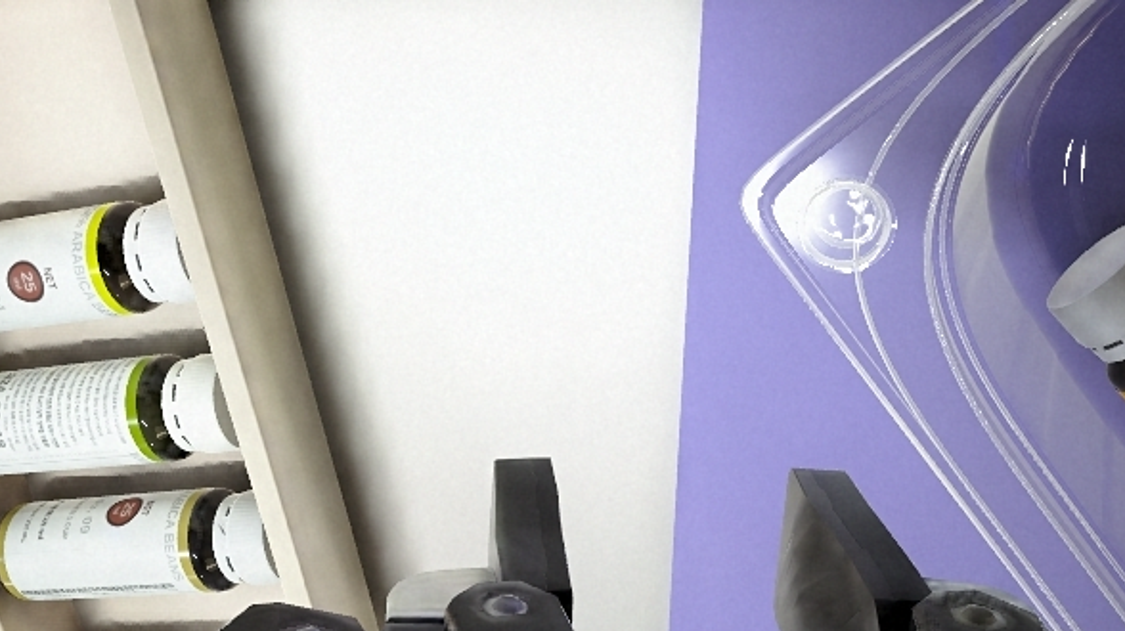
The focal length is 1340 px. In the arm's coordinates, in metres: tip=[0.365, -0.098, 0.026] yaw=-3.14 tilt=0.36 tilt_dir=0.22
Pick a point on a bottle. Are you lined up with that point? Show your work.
Bottle: at (75, 413)
Spot straight below the gripper: (765, 288)
Gap right in the image ≈ -0.143 m
Gap up in the image ≈ -0.043 m
Image right, in the arm's axes = (cos(yaw), sin(yaw)) = (cos(-3.14), sin(-3.14)) = (-1.000, -0.002)
Image up, in the arm's axes = (-sin(yaw), cos(yaw)) = (0.002, -1.000)
Move = gap right · image right + gap up · image up = -0.143 · (-1.000, -0.002) + (-0.043) · (0.002, -1.000) = (0.143, 0.043) m
Goal = tip + move = (0.365, -0.098) + (0.143, 0.043) = (0.508, -0.055) m
Distance to move = √(0.143² + 0.043²) = 0.149 m
Lined up (within 0.02 m)? 0.149 ≥ 0.02, so no
